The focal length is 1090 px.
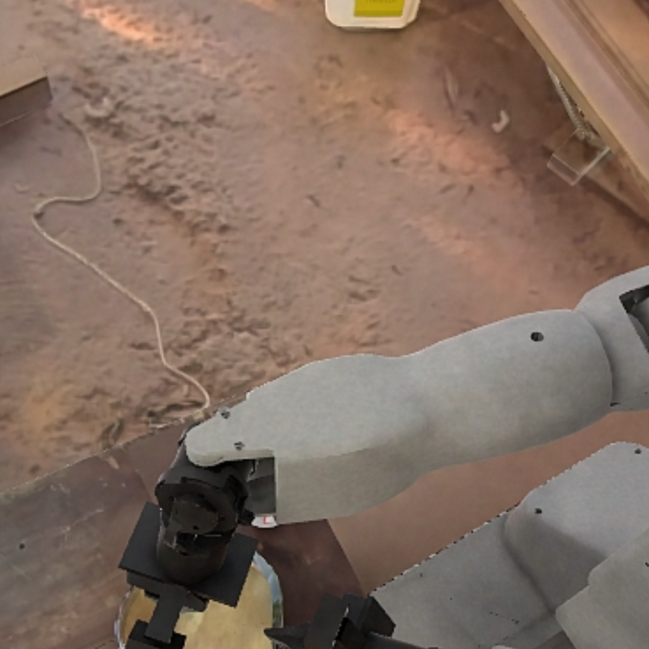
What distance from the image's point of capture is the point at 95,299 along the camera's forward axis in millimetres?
2011

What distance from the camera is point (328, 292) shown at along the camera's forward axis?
204.1 centimetres

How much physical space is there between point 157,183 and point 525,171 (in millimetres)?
733

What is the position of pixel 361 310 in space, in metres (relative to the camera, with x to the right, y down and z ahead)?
(0.069, -0.025, 2.030)

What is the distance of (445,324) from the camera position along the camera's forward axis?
203.6cm

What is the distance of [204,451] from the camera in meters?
0.763

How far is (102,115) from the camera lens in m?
2.197

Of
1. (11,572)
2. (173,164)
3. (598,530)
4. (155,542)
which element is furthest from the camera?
(173,164)

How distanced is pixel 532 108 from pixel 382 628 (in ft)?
5.153

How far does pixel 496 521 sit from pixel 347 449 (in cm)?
90.5

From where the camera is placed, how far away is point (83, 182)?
6.979 feet

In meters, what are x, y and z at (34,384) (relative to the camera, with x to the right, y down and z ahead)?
(-0.518, 0.107, 1.924)

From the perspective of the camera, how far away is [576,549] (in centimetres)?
145.4

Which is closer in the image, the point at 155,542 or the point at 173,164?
the point at 155,542

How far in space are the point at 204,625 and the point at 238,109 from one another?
55.11 inches

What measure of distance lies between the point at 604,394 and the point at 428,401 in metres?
0.145

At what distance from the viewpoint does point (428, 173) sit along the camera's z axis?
86.15 inches

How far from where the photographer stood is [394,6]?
2.256 m

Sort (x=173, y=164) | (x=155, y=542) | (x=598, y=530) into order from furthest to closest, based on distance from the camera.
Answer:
(x=173, y=164)
(x=598, y=530)
(x=155, y=542)

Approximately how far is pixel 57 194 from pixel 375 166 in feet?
2.054

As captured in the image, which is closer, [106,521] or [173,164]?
[106,521]

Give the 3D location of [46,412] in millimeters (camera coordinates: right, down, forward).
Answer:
(-491, 155, 1901)
